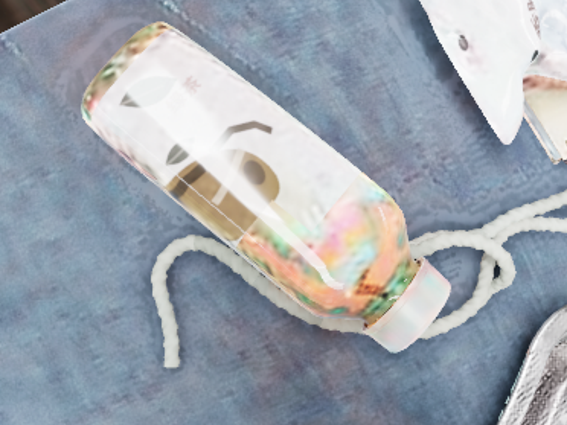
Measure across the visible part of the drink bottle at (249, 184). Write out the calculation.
Physical span ≈ 5.7 cm
Endpoints: (210, 231), (300, 123)
Apparent span = √((300 − 210)² + (231 − 123)²) = 141 px
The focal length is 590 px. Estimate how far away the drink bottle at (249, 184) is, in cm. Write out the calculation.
Depth = focal length × physical span ÷ apparent span = 590 × 5.7 ÷ 141 = 23.9 cm
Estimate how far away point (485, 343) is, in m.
0.279
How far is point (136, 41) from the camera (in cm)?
23.3
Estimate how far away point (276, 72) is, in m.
0.291
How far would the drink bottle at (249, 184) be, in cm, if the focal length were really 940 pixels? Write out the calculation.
Depth = focal length × physical span ÷ apparent span = 940 × 5.7 ÷ 141 = 38.0 cm
